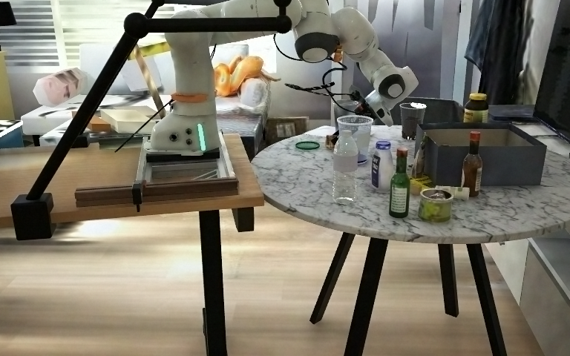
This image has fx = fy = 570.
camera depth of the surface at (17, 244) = 9.9 feet
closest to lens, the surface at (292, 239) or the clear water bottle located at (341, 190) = The clear water bottle located at (341, 190)
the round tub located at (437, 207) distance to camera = 4.6 feet
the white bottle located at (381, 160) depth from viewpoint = 5.2 feet
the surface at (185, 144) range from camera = 5.3 feet
